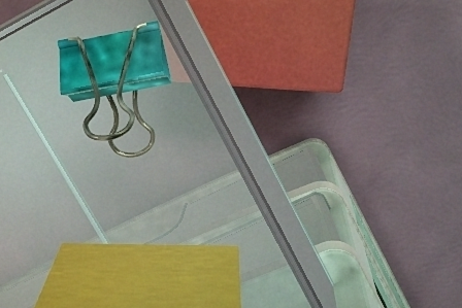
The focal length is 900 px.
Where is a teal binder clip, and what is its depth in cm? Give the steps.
Position in the image: (116, 71)
Opposite edges: (105, 35), (129, 157)
Size in pixels = sqrt((129 - 105)**2 + (157 - 35)**2) = 124 px
True size ~ 3.9 cm
Depth = focal length * true size / size in pixels = 900 * 3.9 / 124 = 28.3 cm
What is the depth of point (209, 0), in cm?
32.4
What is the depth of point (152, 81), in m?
0.27
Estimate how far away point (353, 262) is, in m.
0.29
